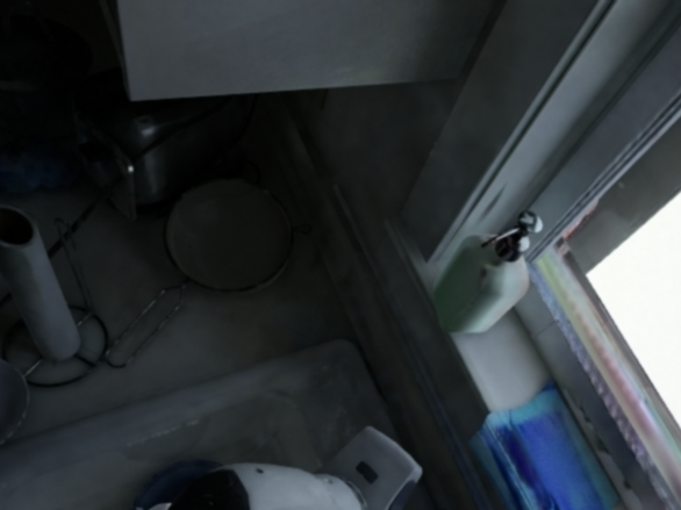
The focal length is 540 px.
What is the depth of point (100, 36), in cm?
106.6
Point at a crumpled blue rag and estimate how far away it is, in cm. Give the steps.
Pixel: (36, 160)
Edge pixels: (25, 137), (34, 187)
Span in the image = sqrt((34 - 25)^2 + (187 - 137)^2) = 51 px
Physical span: about 7.7 cm
Depth = focal length * physical span / span in the image = 540 * 7.7 / 51 = 81.5 cm
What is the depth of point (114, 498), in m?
0.84
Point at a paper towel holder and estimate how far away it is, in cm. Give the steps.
Pixel: (21, 263)
Edge pixels: (9, 290), (53, 270)
Span in the image = sqrt((53 - 9)^2 + (290 - 270)^2) = 48 px
Physical span: about 5.3 cm
Depth = focal length * physical span / span in the image = 540 * 5.3 / 48 = 59.6 cm
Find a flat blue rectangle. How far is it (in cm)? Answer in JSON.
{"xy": [537, 451], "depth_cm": 63.1}
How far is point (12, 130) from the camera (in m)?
0.90
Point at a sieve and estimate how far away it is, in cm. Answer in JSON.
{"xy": [199, 242], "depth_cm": 90.1}
